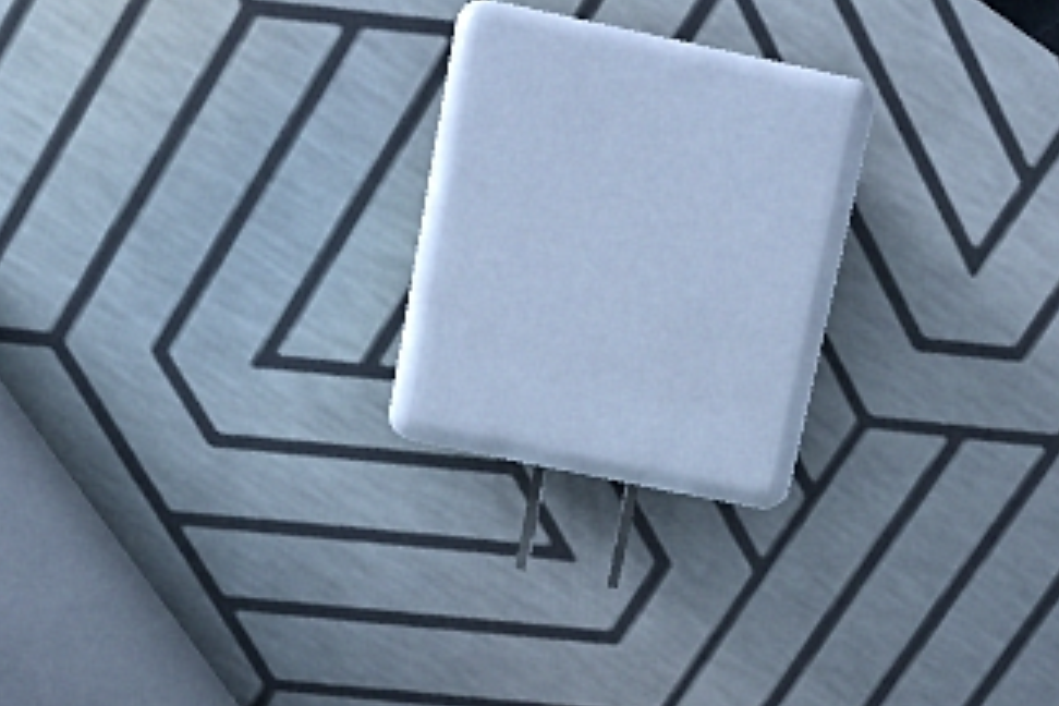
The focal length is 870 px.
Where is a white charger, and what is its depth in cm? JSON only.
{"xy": [648, 214], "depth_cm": 10.0}
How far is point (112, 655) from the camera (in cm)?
11.8
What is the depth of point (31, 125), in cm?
12.6
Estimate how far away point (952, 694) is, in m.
0.139
